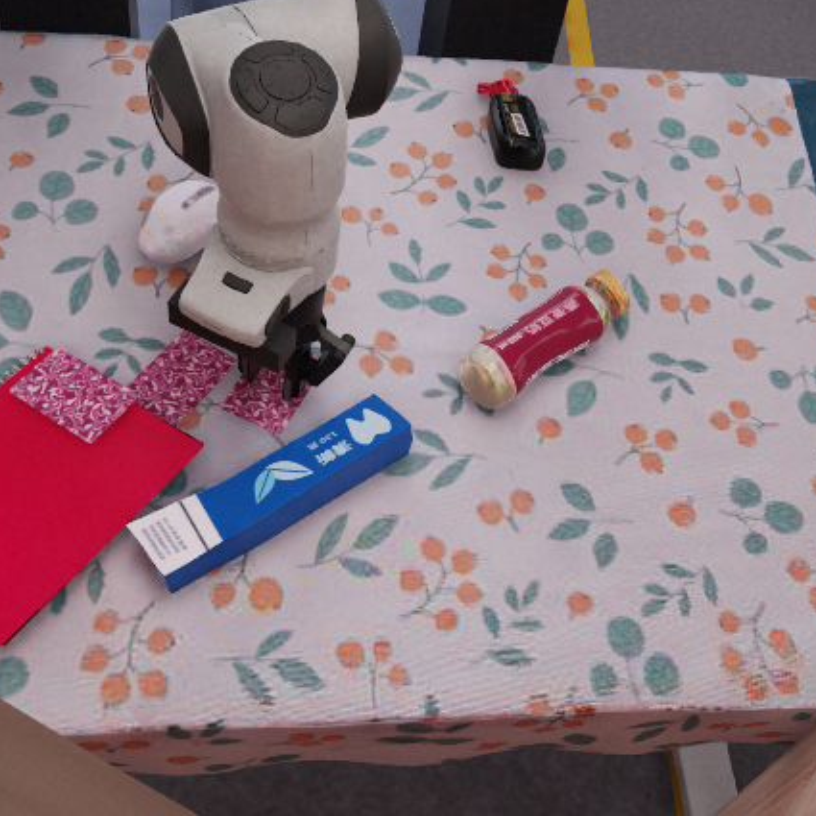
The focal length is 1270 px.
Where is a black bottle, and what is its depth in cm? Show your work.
Pixel: (509, 152)
Endpoints: (487, 131), (540, 131)
Span in the image = 540 - 487 = 53 px
Real span ≈ 5.4 cm
Depth = focal length * real span / span in the image = 1270 * 5.4 / 53 = 129.4 cm
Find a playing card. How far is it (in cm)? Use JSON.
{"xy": [62, 396], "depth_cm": 102.2}
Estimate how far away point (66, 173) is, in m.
1.18
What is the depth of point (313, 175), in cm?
81.9
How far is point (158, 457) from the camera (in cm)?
100.1
